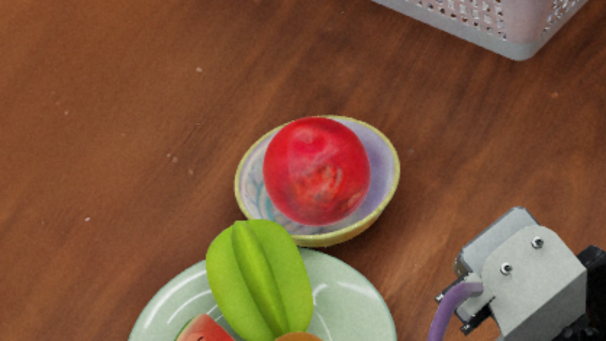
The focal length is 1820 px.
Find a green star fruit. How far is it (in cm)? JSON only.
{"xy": [254, 288], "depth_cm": 121.9}
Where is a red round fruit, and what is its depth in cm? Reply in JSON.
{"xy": [306, 180], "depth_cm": 127.7}
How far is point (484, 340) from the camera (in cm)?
124.0
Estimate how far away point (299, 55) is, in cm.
145.4
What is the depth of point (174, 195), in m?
1.368
